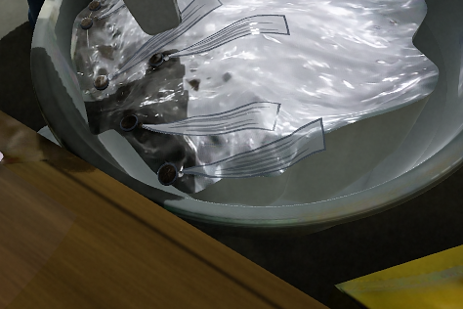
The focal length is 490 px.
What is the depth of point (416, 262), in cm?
45.7
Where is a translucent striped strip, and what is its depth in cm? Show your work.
Location: (266, 159)
Opposite edges: (162, 184), (325, 136)
Size in pixels = sqrt((325 - 162)^2 + (184 - 136)^2) = 170 px
True size: about 17.8 cm
Distance from the camera = focal length * true size / size in pixels = 490 * 17.8 / 170 = 51.3 cm
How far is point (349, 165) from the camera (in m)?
0.563
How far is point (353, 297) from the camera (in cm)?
44.4
